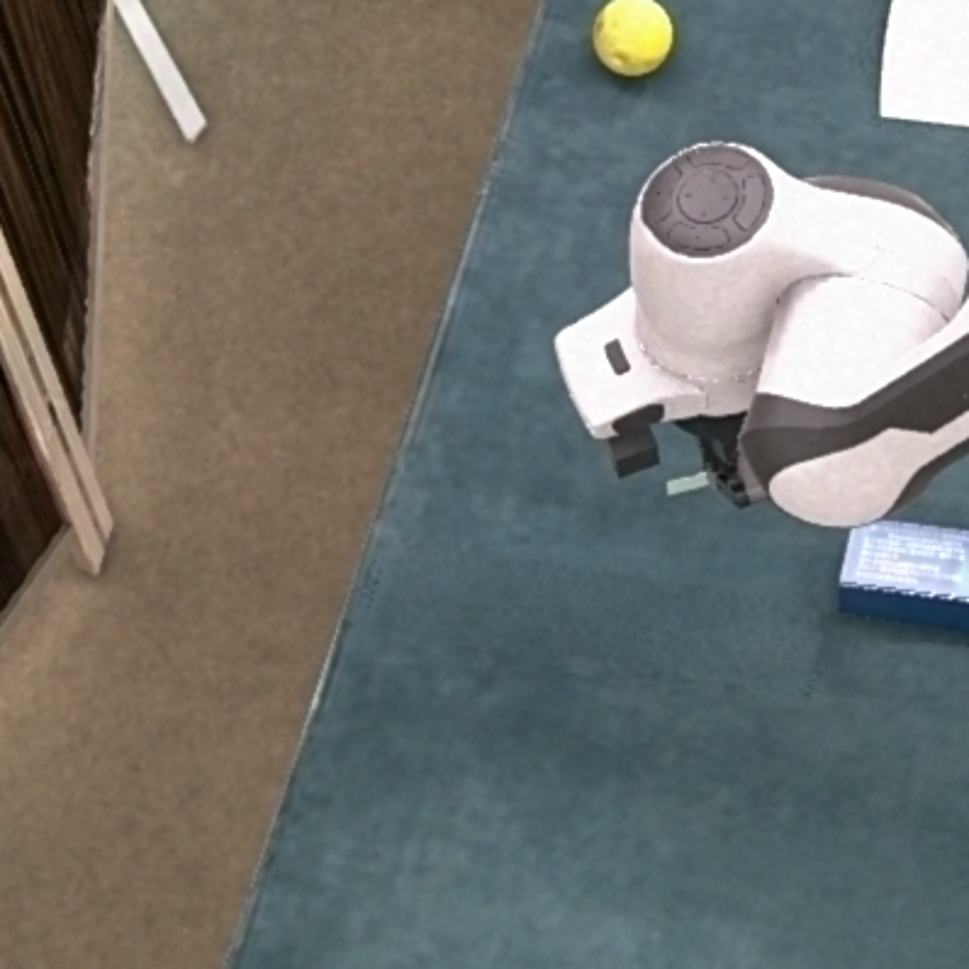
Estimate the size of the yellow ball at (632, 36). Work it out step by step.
Real size ≈ 5.1 cm
Edge pixels: (604, 7), (659, 63)
Size in the image = √((659 − 604)² + (63 − 7)²) = 78 px
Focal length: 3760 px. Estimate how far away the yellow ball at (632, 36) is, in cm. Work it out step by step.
Distance from the camera = focal length × real size ÷ size in the image = 3760 × 5.1 ÷ 78 = 245.8 cm
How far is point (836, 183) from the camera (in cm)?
201.3
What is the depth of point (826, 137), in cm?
246.5
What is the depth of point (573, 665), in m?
2.30
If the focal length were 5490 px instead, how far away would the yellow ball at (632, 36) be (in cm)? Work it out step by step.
Distance from the camera = focal length × real size ÷ size in the image = 5490 × 5.1 ÷ 78 = 359.0 cm
